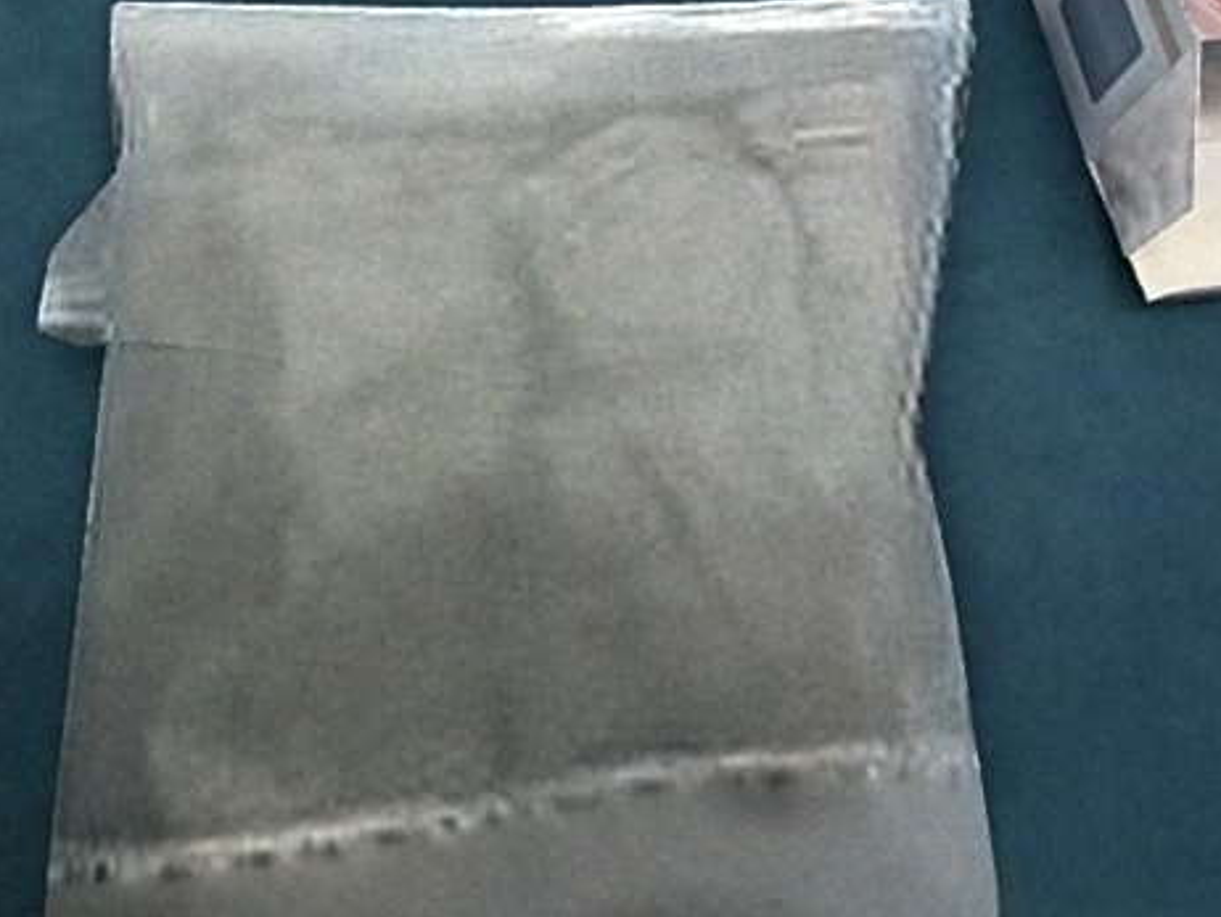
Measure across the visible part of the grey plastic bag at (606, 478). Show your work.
Physical span ~ 17.4 cm
Edge pixels: (90, 488), (927, 472)
Span in the image = sqrt((927 - 90)**2 + (488 - 472)**2) = 837 px
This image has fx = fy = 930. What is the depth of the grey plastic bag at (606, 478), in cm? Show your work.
Distance = focal length * physical span / span in the image = 930 * 17.4 / 837 = 19.3 cm
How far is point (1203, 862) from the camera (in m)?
0.178
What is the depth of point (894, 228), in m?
0.198
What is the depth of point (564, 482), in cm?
18.2
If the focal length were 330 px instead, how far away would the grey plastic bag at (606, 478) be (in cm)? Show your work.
Distance = focal length * physical span / span in the image = 330 * 17.4 / 837 = 6.9 cm
